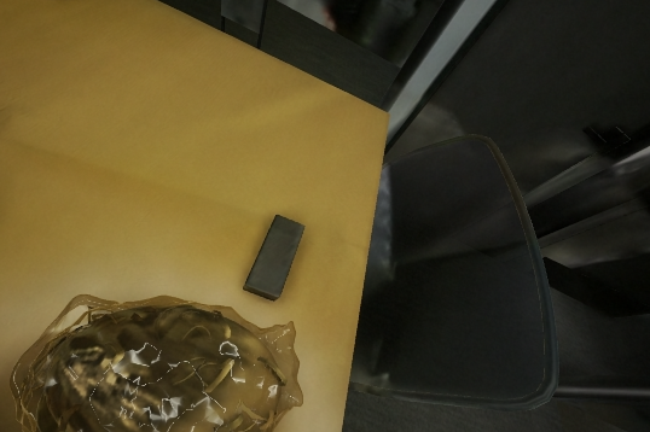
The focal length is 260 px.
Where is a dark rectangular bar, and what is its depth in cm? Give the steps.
Position in the image: (262, 278)
Endpoints: (259, 296), (290, 219)
Apparent size = √((290 − 259)² + (296 − 219)²) = 83 px
Physical size ≈ 12.8 cm
Depth = focal length × physical size / apparent size = 260 × 12.8 / 83 = 40.1 cm
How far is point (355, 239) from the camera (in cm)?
48.0
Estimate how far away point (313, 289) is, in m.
0.410
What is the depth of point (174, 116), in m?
0.490
